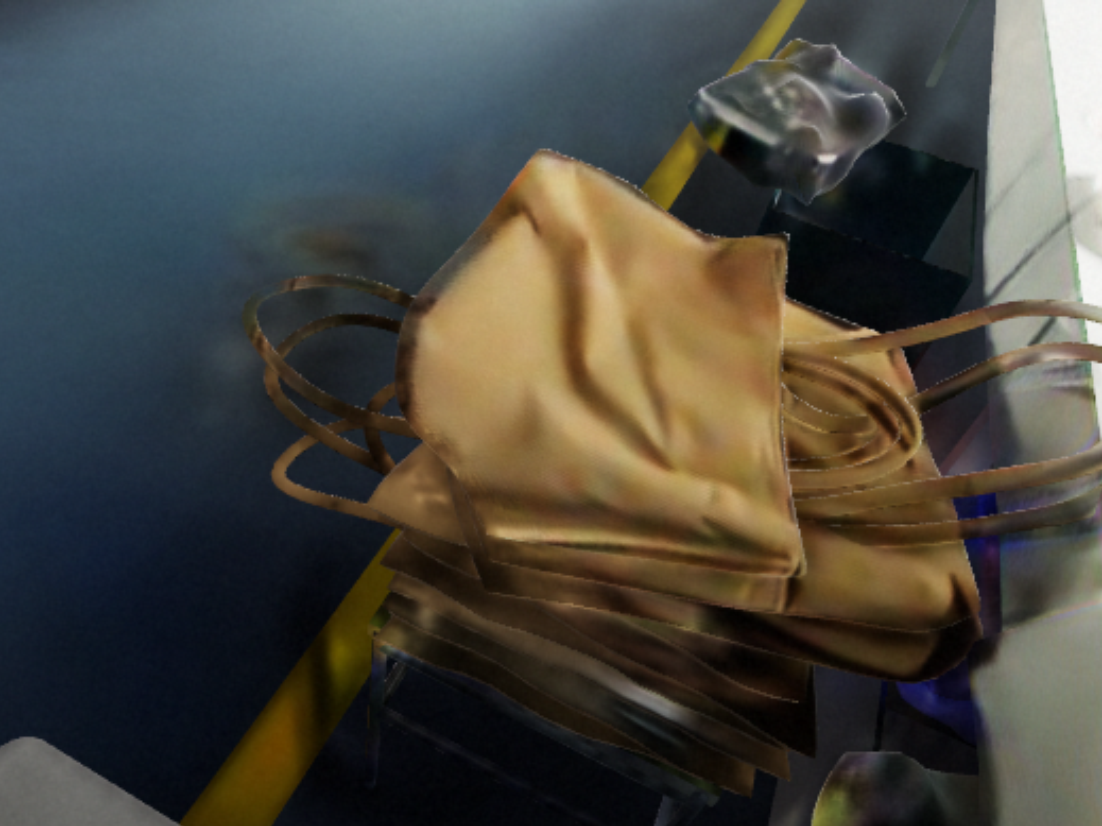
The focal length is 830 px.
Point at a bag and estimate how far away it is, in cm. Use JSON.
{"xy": [650, 398], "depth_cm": 71.1}
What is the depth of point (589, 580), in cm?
62.7
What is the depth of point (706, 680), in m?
0.69
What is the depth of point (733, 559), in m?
0.60
